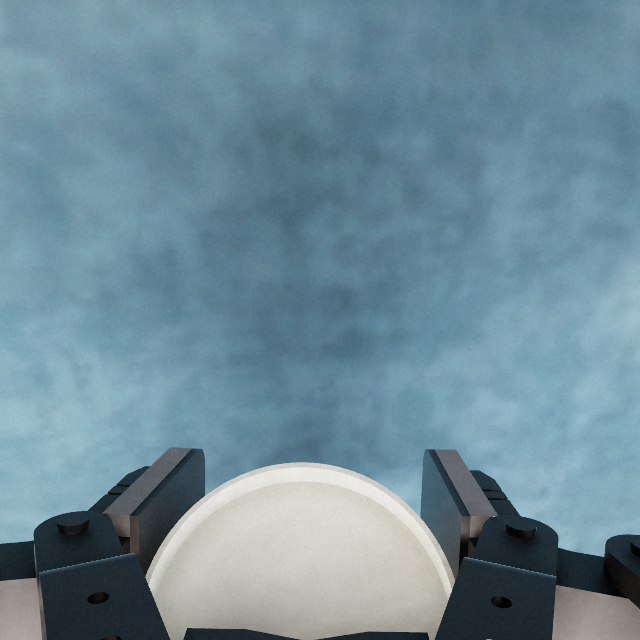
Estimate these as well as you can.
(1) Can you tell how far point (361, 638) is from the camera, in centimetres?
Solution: 8.1
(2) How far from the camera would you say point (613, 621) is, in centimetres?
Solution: 9.8
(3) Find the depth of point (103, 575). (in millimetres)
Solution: 82
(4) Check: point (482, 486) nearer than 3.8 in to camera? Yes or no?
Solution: no
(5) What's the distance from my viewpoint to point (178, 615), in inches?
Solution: 4.4
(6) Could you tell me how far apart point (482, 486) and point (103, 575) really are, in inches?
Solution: 3.3
